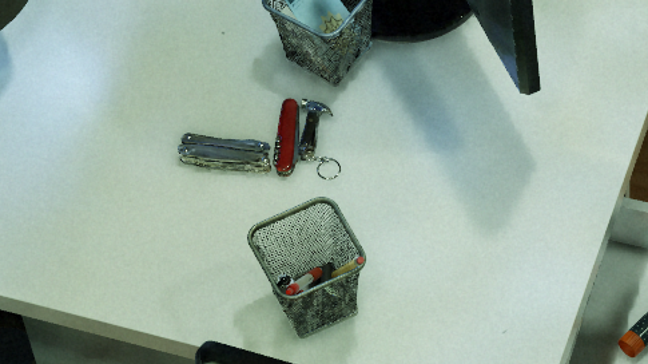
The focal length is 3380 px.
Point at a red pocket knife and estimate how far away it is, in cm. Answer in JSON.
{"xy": [289, 161], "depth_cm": 355.5}
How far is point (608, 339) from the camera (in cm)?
375.8
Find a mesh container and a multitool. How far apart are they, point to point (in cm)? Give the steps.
Mesh container: pixel (298, 308), depth ≈ 348.7 cm
Multitool: pixel (253, 159), depth ≈ 355.2 cm
Difference in the image plane ≈ 16.9 cm
Depth difference = 355.2 − 348.7 = 6.5 cm
Straight-line distance = √(difference in the image plane² + depth difference²) = √(16.9² + 6.5²) = 18.1 cm
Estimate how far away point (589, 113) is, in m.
3.603
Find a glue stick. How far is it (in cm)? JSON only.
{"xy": [636, 341], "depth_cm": 372.7}
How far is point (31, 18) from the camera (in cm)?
365.9
